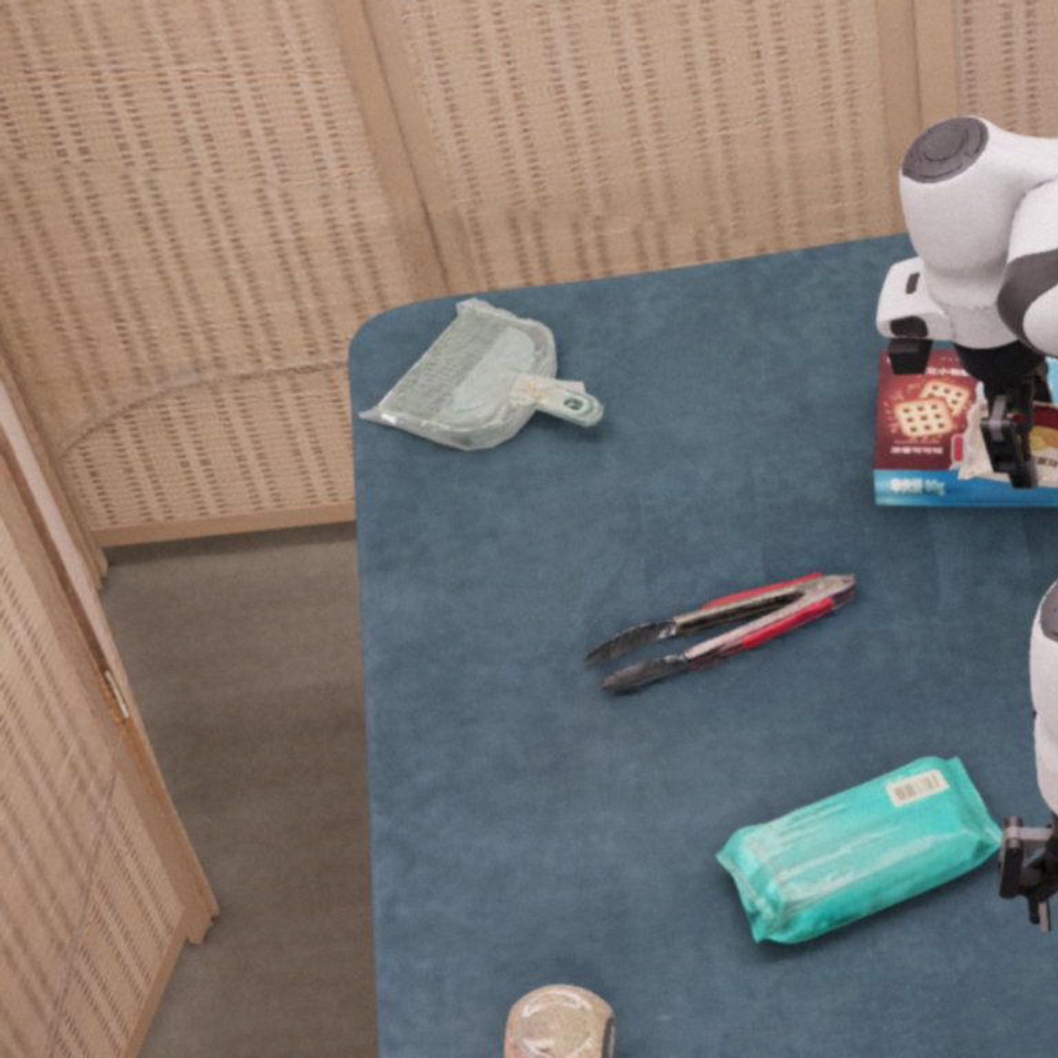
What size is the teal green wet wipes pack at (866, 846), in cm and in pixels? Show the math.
True span ≈ 20.5 cm
Opposite edges: (741, 897), (983, 800)
Span in the image = √((983 − 741)² + (897 − 800)²) = 261 px
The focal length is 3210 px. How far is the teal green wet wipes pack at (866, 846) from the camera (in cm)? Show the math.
Distance from the camera = focal length × true span ÷ span in the image = 3210 × 20.5 ÷ 261 = 252.1 cm
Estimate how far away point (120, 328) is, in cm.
343.6
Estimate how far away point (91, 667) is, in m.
3.060
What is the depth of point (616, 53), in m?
3.186
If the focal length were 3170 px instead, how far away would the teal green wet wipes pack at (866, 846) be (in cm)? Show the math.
Distance from the camera = focal length × true span ÷ span in the image = 3170 × 20.5 ÷ 261 = 249.0 cm
